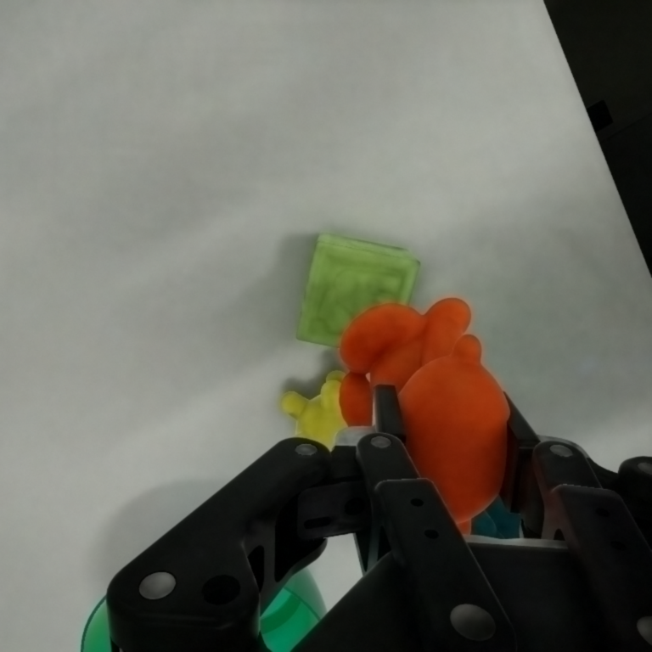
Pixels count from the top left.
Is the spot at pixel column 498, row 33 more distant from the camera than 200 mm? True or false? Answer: true
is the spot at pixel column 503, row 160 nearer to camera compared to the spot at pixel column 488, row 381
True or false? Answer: false
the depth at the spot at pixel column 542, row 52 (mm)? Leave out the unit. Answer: 278
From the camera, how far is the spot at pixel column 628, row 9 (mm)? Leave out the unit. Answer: 823
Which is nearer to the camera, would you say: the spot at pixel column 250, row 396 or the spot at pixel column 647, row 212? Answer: spot at pixel column 250, row 396
